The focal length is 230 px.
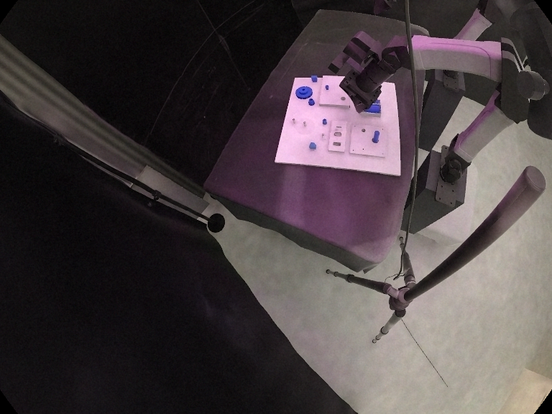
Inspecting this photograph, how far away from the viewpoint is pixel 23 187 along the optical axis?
12.29 inches

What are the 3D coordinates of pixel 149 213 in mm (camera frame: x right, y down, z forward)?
(-584, 31, 939)

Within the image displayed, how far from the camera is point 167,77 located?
81.8cm

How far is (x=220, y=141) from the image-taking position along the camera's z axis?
1.32 metres

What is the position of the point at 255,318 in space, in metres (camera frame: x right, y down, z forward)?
(-0.107, 0.585, 1.094)

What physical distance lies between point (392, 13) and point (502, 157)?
4.434ft

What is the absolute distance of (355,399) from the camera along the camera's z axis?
38.45 inches

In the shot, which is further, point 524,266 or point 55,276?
point 524,266

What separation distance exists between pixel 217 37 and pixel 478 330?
7.806 ft

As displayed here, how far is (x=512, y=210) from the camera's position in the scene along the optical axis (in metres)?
0.11

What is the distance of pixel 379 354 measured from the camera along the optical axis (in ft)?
3.41

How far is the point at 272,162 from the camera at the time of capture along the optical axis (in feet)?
2.34

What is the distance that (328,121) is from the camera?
696mm

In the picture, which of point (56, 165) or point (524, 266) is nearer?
point (56, 165)

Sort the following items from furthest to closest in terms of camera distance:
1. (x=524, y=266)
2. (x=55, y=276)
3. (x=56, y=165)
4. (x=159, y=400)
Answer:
(x=524, y=266)
(x=56, y=165)
(x=159, y=400)
(x=55, y=276)

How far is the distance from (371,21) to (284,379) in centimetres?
180.0

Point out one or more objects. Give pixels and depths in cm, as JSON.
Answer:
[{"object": "light stand", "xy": [397, 302], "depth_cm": 40.6}]

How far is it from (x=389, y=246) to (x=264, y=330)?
83.9 centimetres
